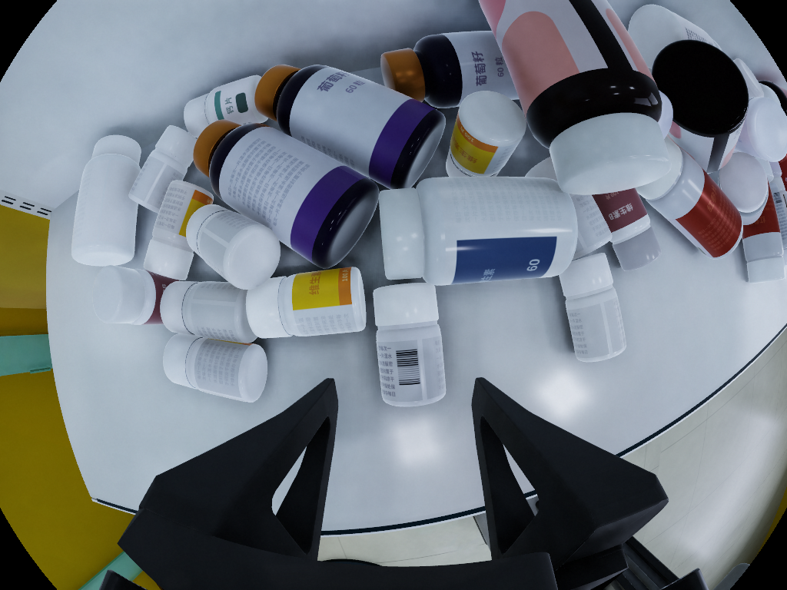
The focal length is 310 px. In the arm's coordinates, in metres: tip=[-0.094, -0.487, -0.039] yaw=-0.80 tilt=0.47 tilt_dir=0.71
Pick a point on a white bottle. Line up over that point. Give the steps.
White bottle: at (471, 238)
Going straight down, the gripper lands at: (403, 382)
Gap right in the image ≈ 0.026 m
Gap up in the image ≈ 0.058 m
Image right, in the arm's axes = (cos(yaw), sin(yaw)) = (cos(-0.80), sin(-0.80)) = (0.697, -0.717)
Image up, in the arm's axes = (-sin(yaw), cos(yaw)) = (0.717, 0.697)
Move = gap right × image right + gap up × image up = 0.026 × (0.697, -0.717) + 0.058 × (0.717, 0.697) = (0.060, 0.022) m
Target = tip + move = (-0.094, -0.487) + (0.060, 0.022) = (-0.034, -0.465) m
Length of the move = √(0.060² + 0.022²) = 0.064 m
Lined up to begin with (within 0.02 m)? 0.064 ≥ 0.02, so no
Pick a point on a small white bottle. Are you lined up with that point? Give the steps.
Small white bottle: at (598, 315)
Going straight down, the gripper lands at: (403, 382)
Gap right in the image ≈ 0.097 m
Gap up in the image ≈ 0.027 m
Image right, in the arm's axes = (cos(yaw), sin(yaw)) = (cos(-0.80), sin(-0.80)) = (0.697, -0.717)
Image up, in the arm's axes = (-sin(yaw), cos(yaw)) = (0.717, 0.697)
Move = gap right × image right + gap up × image up = 0.097 × (0.697, -0.717) + 0.027 × (0.717, 0.697) = (0.087, -0.051) m
Target = tip + move = (-0.094, -0.487) + (0.087, -0.051) = (-0.007, -0.538) m
Length of the move = √(0.087² + (-0.051)²) = 0.101 m
Lined up (within 0.02 m)? 0.101 ≥ 0.02, so no
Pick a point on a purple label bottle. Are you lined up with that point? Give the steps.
Purple label bottle: at (293, 177)
Going straight down, the gripper lands at: (403, 382)
Gap right in the image ≈ -0.045 m
Gap up in the image ≈ 0.086 m
Image right, in the arm's axes = (cos(yaw), sin(yaw)) = (cos(-0.80), sin(-0.80)) = (0.697, -0.717)
Image up, in the arm's axes = (-sin(yaw), cos(yaw)) = (0.717, 0.697)
Move = gap right × image right + gap up × image up = -0.045 × (0.697, -0.717) + 0.086 × (0.717, 0.697) = (0.030, 0.092) m
Target = tip + move = (-0.094, -0.487) + (0.030, 0.092) = (-0.064, -0.395) m
Length of the move = √(0.030² + 0.092²) = 0.097 m
Lined up (within 0.02 m)? 0.097 ≥ 0.02, so no
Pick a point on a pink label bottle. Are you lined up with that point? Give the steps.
Pink label bottle: at (610, 120)
Going straight down, the gripper lands at: (403, 382)
Gap right in the image ≈ 0.069 m
Gap up in the image ≈ 0.092 m
Image right, in the arm's axes = (cos(yaw), sin(yaw)) = (cos(-0.80), sin(-0.80)) = (0.697, -0.717)
Image up, in the arm's axes = (-sin(yaw), cos(yaw)) = (0.717, 0.697)
Move = gap right × image right + gap up × image up = 0.069 × (0.697, -0.717) + 0.092 × (0.717, 0.697) = (0.114, 0.015) m
Target = tip + move = (-0.094, -0.487) + (0.114, 0.015) = (0.020, -0.472) m
Length of the move = √(0.114² + 0.015²) = 0.115 m
Lined up (within 0.02 m)? 0.115 ≥ 0.02, so no
